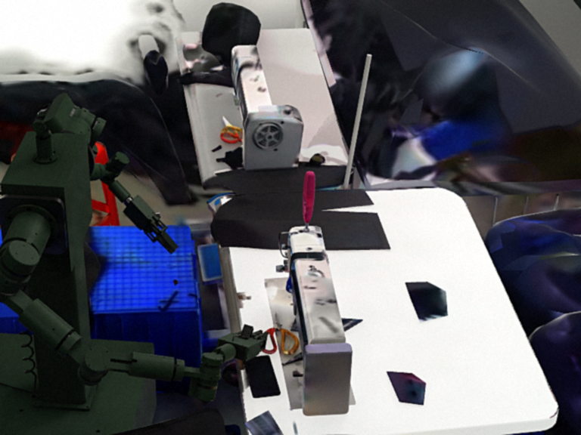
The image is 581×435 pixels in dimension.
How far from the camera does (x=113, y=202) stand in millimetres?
5187

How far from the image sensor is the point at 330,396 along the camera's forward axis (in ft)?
10.973

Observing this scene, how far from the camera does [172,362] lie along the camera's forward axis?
3277 millimetres

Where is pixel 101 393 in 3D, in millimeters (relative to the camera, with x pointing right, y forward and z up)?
(-599, 4024, -558)

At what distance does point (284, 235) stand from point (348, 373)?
2.874 feet

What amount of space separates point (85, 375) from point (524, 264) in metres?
1.593

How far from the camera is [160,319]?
171.23 inches

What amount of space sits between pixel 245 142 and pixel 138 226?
50.7cm

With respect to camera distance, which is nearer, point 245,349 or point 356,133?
point 245,349

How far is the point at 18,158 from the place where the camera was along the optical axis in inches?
140.00

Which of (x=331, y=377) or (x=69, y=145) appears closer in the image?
(x=331, y=377)

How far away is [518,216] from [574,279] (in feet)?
1.659

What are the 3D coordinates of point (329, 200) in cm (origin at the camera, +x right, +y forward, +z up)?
(13.2, 428.2, 5.7)

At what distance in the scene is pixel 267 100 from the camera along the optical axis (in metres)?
4.399

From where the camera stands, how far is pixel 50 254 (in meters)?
3.560

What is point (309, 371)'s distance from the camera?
3.290 m

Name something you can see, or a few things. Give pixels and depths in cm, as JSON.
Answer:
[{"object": "white sewing machine", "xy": [327, 343], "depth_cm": 329.5}, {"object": "dark grey fabric", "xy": [231, 177], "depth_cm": 436.3}, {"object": "grey sewing machine", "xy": [265, 146], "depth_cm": 434.2}]

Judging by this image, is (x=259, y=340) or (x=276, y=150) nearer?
(x=259, y=340)
